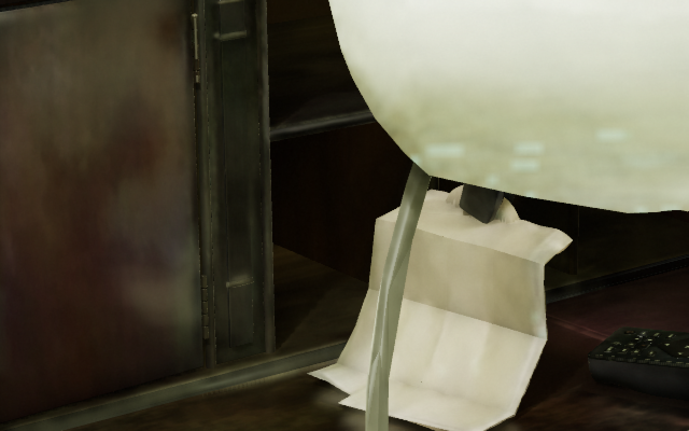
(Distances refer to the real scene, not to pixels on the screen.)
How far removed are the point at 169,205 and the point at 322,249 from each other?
0.235 meters

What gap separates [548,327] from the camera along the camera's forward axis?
139.6cm

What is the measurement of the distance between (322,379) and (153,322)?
10.4 cm

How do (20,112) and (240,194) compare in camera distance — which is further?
(240,194)

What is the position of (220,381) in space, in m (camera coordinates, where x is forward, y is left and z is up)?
(1.306, 0.070, -0.094)

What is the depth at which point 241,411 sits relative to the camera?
127.2 centimetres

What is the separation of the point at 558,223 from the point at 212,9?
0.316 meters

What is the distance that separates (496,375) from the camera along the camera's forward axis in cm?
126.5

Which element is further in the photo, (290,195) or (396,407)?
(290,195)

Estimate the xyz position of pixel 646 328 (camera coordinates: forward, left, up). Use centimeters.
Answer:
(139.1, -18.2, -6.8)

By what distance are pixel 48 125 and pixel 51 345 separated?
0.400 ft

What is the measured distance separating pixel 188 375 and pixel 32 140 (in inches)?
7.02

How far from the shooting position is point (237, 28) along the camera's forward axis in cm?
127.7

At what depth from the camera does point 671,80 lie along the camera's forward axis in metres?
0.450

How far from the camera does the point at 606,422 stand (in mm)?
1247

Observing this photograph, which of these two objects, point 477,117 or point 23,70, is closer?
point 477,117

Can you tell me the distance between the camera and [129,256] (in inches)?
49.99

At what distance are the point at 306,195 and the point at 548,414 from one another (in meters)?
0.302

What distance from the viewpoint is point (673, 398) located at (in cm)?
127.9

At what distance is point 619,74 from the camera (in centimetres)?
45.1

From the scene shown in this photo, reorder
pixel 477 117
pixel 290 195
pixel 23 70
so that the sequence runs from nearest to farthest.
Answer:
1. pixel 477 117
2. pixel 23 70
3. pixel 290 195

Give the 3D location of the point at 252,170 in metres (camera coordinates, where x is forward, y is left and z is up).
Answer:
(1.307, 0.052, 0.025)

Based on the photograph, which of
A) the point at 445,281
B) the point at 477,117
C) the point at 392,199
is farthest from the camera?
the point at 392,199
